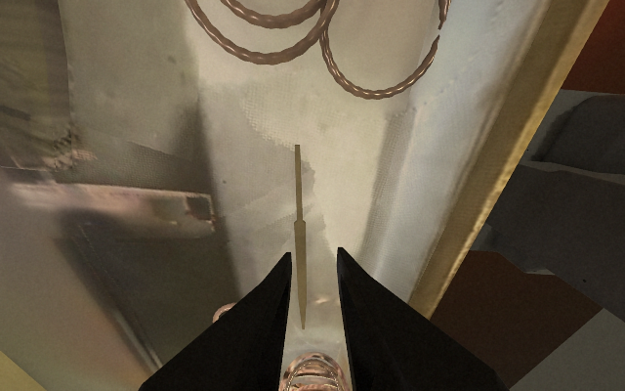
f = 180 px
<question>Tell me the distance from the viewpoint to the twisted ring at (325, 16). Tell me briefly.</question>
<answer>Depth: 69 mm.</answer>
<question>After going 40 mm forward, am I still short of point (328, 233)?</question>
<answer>No.</answer>
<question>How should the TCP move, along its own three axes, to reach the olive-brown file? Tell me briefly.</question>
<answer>It needs 10 mm to the left, 4 mm up and 20 mm forward.</answer>
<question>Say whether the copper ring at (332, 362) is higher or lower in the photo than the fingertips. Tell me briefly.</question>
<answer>The copper ring at (332, 362) is lower in the photo.</answer>
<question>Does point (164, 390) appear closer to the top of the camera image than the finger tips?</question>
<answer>No.</answer>
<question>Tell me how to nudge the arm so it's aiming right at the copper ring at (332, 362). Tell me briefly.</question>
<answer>Go 19 mm to the right and 155 mm down.</answer>
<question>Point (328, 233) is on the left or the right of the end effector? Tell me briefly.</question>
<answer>I'd say right.</answer>
